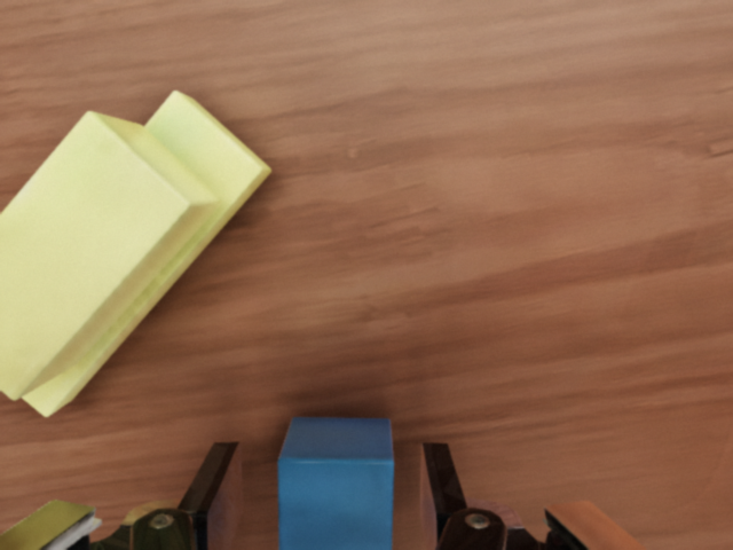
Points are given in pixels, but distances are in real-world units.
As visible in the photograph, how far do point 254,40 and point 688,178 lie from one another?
12.5 cm

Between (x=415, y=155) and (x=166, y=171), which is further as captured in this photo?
(x=415, y=155)

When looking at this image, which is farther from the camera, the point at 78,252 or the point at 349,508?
the point at 349,508

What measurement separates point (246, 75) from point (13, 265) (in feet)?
0.25

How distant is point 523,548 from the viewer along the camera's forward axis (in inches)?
4.88

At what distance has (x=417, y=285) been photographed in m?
0.18

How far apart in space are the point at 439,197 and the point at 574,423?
77mm

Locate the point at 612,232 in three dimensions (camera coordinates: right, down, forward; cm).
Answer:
(6.9, -1.2, 17.3)

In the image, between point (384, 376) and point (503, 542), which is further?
point (384, 376)

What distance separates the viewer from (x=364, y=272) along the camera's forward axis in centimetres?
17.5

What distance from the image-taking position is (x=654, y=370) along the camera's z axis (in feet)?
0.59

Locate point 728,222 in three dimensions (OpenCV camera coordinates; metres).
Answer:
(0.101, -0.015, 0.172)

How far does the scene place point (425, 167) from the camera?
171 mm

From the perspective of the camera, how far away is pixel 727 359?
17.8 cm

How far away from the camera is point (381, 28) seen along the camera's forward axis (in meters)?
0.17

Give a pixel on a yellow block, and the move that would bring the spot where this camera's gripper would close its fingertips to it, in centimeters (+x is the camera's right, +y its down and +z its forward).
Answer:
(128,205), offset (-4.0, -6.9, -4.3)

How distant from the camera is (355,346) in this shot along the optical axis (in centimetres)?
17.9
